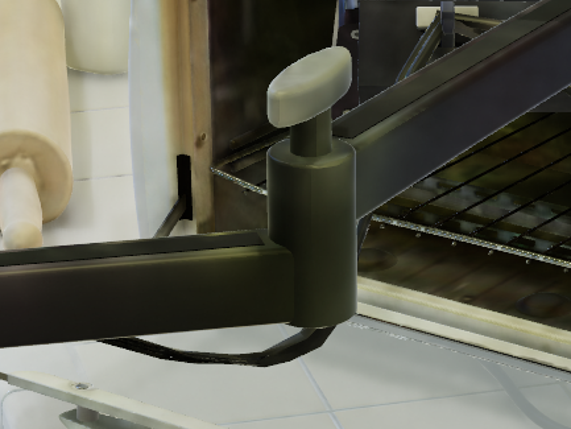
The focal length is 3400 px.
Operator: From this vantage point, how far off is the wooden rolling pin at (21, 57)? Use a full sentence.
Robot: The depth of the wooden rolling pin at (21, 57) is 6.2 feet.
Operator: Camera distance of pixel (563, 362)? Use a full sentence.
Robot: The distance between the lens and pixel (563, 362) is 5.1 feet.
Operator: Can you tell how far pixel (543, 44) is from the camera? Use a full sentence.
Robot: The range from the camera to pixel (543, 44) is 3.4 feet.
